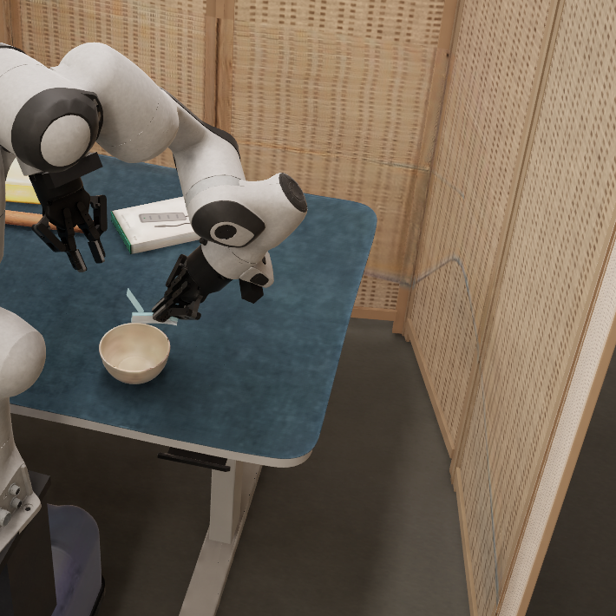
If I'm looking through this camera, how far away is the beige bowl near (138, 346)? In metres, please. Reply in plain English. -> From the viewpoint of this photo, the beige bowl near (138, 346) is 2.14 m away.
If I'm looking through this camera, how far away is the surface at (503, 230)? In metres, please. Reply in plain English. -> From the viewpoint of this photo, the surface at (503, 230) is 2.48 m away.
If I'm looking through this camera, how far away is the surface at (560, 119)? In metres, please. Reply in plain English. -> From the viewpoint of this photo, the surface at (560, 119) is 2.09 m away.
If I'm looking through this camera, how far away is the surface at (445, 234)? In metres, please. Reply in plain English. -> From the viewpoint of this photo, the surface at (445, 234) is 2.88 m away.
If I'm looking through this camera, how far away is the surface at (126, 114)? In metres, please. Reply in plain English. -> From the viewpoint of this photo, the surface at (126, 114) is 1.59 m away.
If I'm looking through this camera, how far away is the surface at (515, 415)? In metres, please. Reply in plain English. -> From the viewpoint of this photo, the surface at (515, 415) is 2.32 m away.
